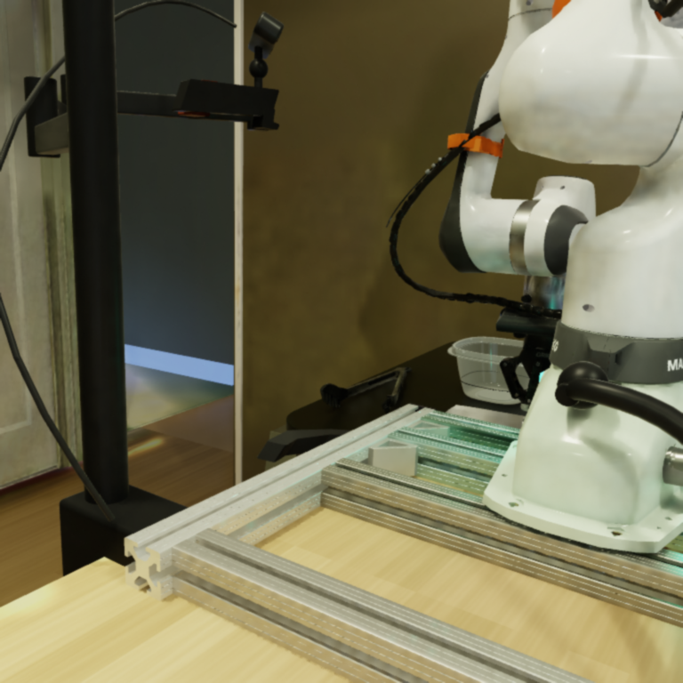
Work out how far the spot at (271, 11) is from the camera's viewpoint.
About 186.6 centimetres from the camera.
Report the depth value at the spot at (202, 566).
Estimated at 48.8 centimetres.
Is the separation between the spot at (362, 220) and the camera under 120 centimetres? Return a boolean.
false
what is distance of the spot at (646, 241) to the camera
Roughly 56.2 centimetres.
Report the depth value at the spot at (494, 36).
It's 158.4 centimetres away.
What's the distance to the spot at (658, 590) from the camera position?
About 51.0 centimetres from the camera.
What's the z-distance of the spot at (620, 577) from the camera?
I'd say 51.2 centimetres.
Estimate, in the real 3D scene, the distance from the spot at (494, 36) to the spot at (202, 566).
About 145.0 centimetres apart.
